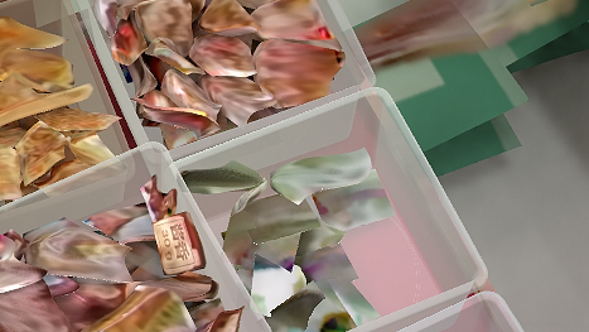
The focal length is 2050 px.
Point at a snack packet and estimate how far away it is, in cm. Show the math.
Position in the image: (159, 44)
Edge pixels: (150, 42), (201, 68)
Span in pixels = √((201 - 150)² + (68 - 42)²) = 57 px
Physical span ≈ 7.2 cm
Distance from the camera = focal length · physical span / span in pixels = 2050 · 7.2 / 57 = 258.9 cm
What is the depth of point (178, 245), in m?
2.365
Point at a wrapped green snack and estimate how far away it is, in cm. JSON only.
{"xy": [332, 172], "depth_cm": 253.1}
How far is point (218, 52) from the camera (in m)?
2.571
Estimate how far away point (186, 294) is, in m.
2.338
